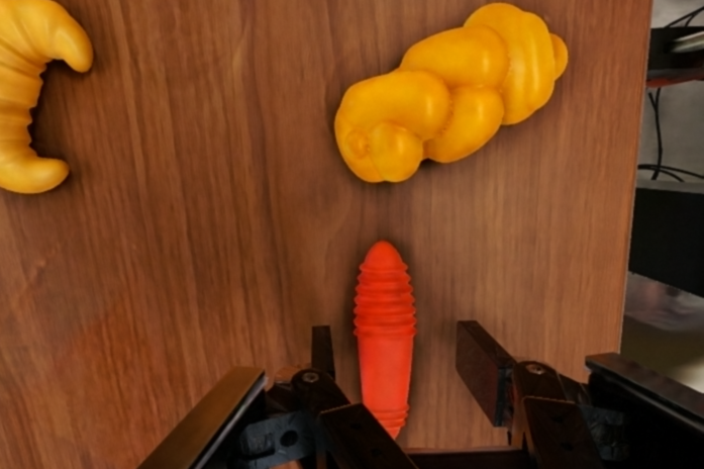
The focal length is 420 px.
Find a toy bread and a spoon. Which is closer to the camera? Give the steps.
Toy bread: at (409, 114), depth ≈ 13.0 cm
Spoon: at (386, 291), depth ≈ 15.6 cm
Depths: 13.0 < 15.6
Closer: toy bread
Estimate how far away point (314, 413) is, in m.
0.102
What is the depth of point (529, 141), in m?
0.157
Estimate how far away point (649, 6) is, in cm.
14.8
